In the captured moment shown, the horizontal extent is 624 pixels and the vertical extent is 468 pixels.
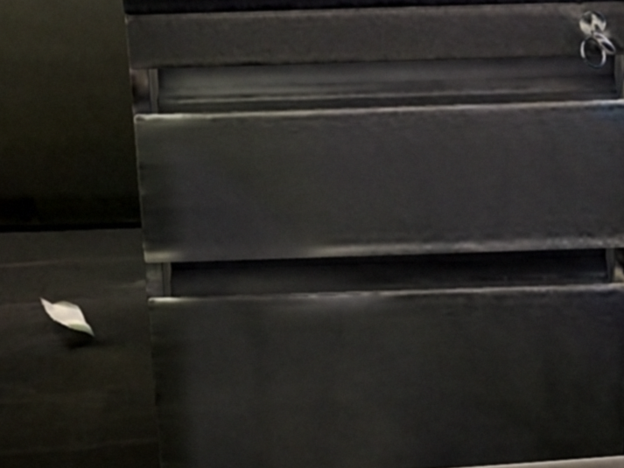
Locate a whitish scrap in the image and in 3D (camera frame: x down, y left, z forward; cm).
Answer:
[67,313], at (8.9, 27.2, 203.3)

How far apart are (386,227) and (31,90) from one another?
907mm

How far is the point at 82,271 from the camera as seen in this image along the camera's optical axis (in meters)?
2.168

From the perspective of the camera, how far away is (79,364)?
6.452ft

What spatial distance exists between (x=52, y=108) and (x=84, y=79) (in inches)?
2.16

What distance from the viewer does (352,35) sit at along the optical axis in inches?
51.95

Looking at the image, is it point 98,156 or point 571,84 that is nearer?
point 571,84

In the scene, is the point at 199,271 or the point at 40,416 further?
the point at 40,416

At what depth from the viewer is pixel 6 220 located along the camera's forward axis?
2.263 meters

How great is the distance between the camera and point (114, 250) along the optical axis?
2216 mm

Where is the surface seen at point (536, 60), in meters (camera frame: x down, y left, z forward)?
(-0.130, -0.168, 1.361)

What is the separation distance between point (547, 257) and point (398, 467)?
0.212 meters

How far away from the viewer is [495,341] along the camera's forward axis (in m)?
1.431

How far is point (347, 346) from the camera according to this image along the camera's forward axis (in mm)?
1431

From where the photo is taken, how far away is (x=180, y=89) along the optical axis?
1.367 metres

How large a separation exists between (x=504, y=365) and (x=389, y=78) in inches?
9.93

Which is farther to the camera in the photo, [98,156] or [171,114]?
[98,156]

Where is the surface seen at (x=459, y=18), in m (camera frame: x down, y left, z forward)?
(-0.156, -0.107, 1.315)
